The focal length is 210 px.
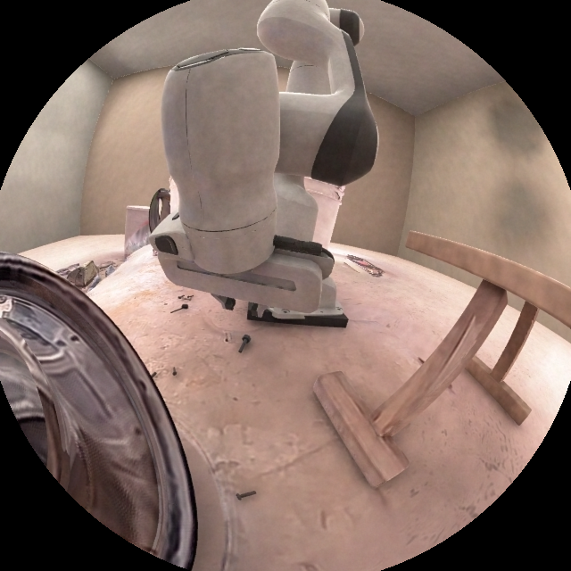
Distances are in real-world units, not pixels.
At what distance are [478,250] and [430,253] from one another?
0.065 metres

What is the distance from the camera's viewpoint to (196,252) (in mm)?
164

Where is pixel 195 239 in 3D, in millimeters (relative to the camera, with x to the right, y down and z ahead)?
(-71, -36, 151)

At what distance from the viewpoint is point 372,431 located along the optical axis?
0.514 feet

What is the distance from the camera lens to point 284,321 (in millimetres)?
389

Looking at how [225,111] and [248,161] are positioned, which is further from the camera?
[248,161]

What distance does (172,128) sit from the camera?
8.5 centimetres

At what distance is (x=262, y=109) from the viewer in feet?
0.296

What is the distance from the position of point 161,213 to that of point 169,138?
89.6 centimetres

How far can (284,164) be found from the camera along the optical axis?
177mm

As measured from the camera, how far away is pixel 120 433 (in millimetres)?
78

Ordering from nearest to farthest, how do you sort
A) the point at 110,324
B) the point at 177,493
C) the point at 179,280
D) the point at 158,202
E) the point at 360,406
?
1. the point at 177,493
2. the point at 110,324
3. the point at 360,406
4. the point at 179,280
5. the point at 158,202

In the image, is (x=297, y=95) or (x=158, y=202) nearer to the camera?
(x=297, y=95)

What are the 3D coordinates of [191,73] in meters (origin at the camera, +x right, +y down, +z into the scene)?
(-0.051, -0.114, 0.061)

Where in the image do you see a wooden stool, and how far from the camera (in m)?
[456,356], 0.128 m

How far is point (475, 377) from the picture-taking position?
0.828 feet

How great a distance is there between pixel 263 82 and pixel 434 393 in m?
0.263

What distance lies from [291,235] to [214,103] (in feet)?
0.975
